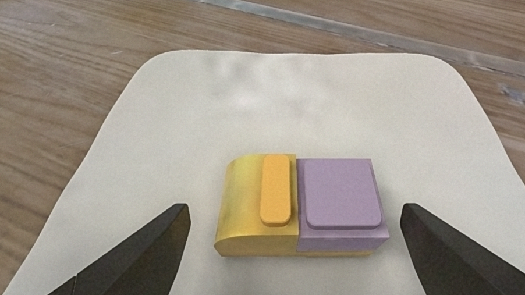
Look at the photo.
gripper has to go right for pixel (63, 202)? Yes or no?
No
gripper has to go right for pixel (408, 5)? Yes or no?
Yes
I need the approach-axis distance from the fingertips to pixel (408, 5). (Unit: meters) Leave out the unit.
0.209
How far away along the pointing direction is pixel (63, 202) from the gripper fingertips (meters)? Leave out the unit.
0.019
